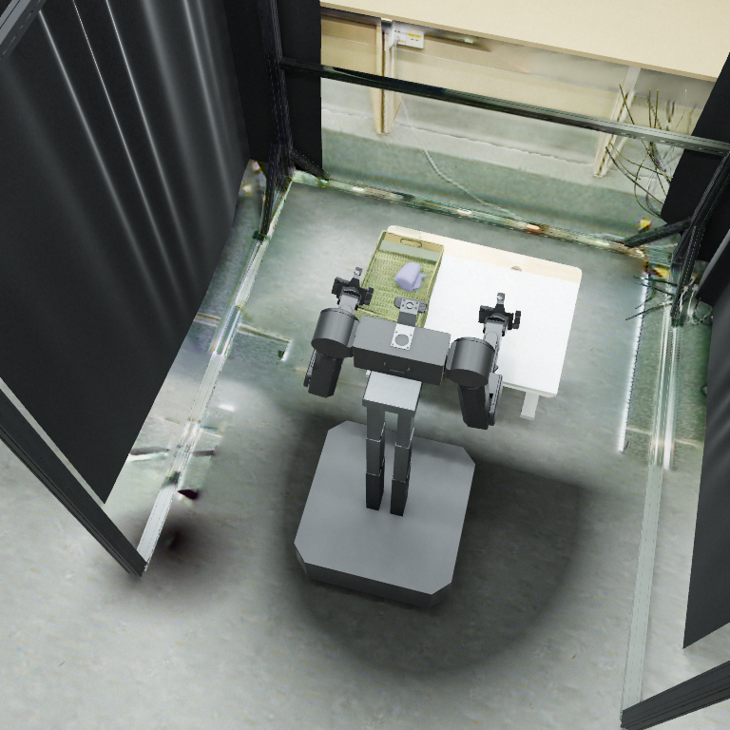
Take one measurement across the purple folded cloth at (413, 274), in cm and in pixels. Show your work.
Real span ≈ 11.3 cm
Endpoints: (401, 287), (421, 267)
Span in pixels = √((421 − 401)² + (287 − 267)²) = 28 px
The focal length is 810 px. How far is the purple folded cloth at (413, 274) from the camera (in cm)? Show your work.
Distance from the camera = focal length × real span ÷ span in pixels = 810 × 11.3 ÷ 28 = 326.9 cm
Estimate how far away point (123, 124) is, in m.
2.760
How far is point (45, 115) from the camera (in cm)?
232.4
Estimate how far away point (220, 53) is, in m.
3.586
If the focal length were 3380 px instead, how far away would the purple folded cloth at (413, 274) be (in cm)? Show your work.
Distance from the camera = focal length × real span ÷ span in pixels = 3380 × 11.3 ÷ 28 = 1364.1 cm
